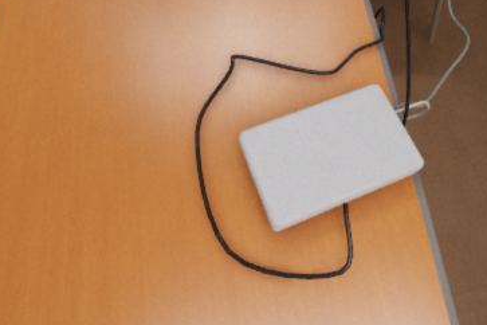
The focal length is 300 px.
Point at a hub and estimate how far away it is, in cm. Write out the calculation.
Pixel: (318, 157)
Edge pixels: (255, 183), (402, 124)
Size in the image = √((402 − 255)² + (183 − 124)²) = 158 px
Real size ≈ 14.7 cm
Distance from the camera = focal length × real size / size in the image = 300 × 14.7 / 158 = 27.9 cm
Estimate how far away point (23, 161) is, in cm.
28.3
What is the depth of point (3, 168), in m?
0.281
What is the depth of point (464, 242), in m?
0.980
